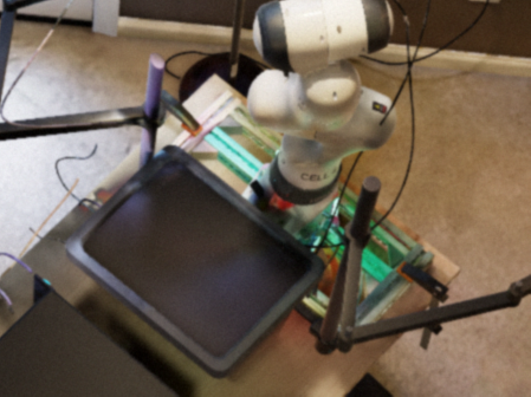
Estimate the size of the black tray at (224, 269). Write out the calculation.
True size ≈ 37.4 cm
Edges: (114, 193), (281, 330)
Size in pixels = √((281 - 114)² + (330 - 193)²) = 216 px
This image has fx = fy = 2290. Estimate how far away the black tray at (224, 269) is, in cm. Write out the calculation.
Depth = focal length · true size / size in pixels = 2290 · 37.4 / 216 = 396.5 cm
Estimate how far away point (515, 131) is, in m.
5.189
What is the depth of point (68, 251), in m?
3.903
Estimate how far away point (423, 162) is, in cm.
514.1
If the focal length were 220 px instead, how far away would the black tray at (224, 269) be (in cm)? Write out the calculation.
Depth = focal length · true size / size in pixels = 220 · 37.4 / 216 = 38.1 cm
